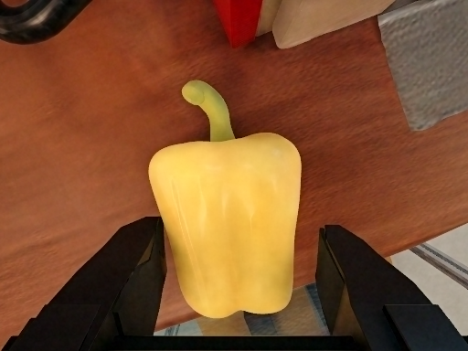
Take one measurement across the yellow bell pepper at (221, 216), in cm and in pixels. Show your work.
True size: about 6.2 cm
Endpoints: (214, 317), (229, 113)
Size in the image = sqrt((229 - 214)^2 + (317 - 113)^2) = 205 px
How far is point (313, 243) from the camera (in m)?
0.122
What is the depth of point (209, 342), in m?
0.061
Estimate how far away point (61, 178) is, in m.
0.118
